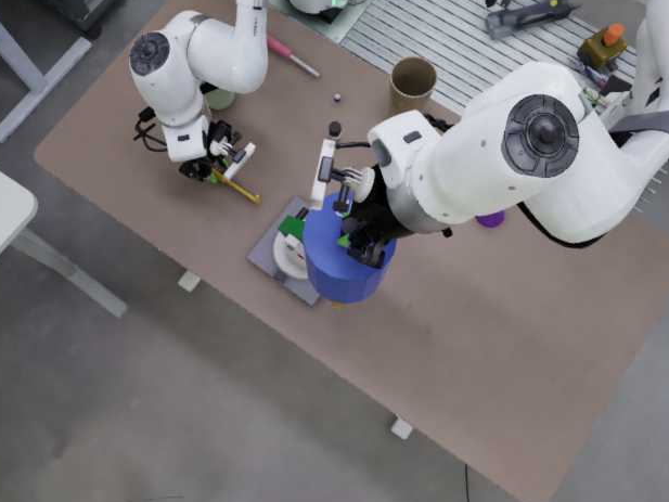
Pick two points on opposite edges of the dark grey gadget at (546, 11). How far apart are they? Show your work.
Physical size ≈ 25.1 cm
Edge pixels: (486, 28), (580, 2)
Size in pixels = sqrt((580 - 486)^2 + (28 - 2)^2) = 98 px
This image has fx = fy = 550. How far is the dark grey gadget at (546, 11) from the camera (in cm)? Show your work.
Distance from the camera = focal length * physical size / size in pixels = 550 * 25.1 / 98 = 140.9 cm
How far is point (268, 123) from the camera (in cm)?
121.0
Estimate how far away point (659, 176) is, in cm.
207.5
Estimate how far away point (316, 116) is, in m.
1.209
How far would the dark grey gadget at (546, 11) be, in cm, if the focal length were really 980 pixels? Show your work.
Distance from the camera = focal length * physical size / size in pixels = 980 * 25.1 / 98 = 251.0 cm
